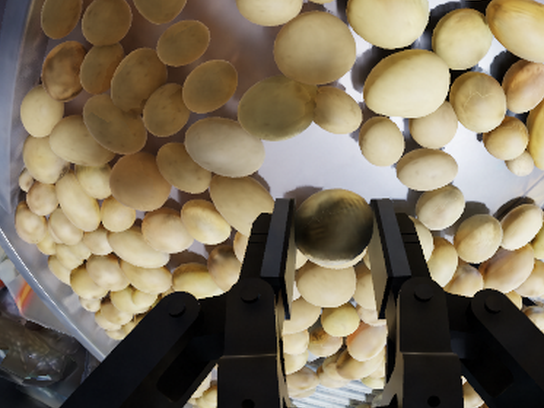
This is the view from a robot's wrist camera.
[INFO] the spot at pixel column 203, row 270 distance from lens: 27 cm.
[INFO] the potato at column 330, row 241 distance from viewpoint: 10 cm.
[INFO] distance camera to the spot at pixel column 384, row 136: 16 cm.
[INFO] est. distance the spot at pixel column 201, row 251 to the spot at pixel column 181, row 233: 5 cm.
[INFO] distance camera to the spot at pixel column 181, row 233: 23 cm.
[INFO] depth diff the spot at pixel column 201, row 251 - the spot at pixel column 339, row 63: 14 cm.
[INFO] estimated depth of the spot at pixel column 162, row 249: 24 cm.
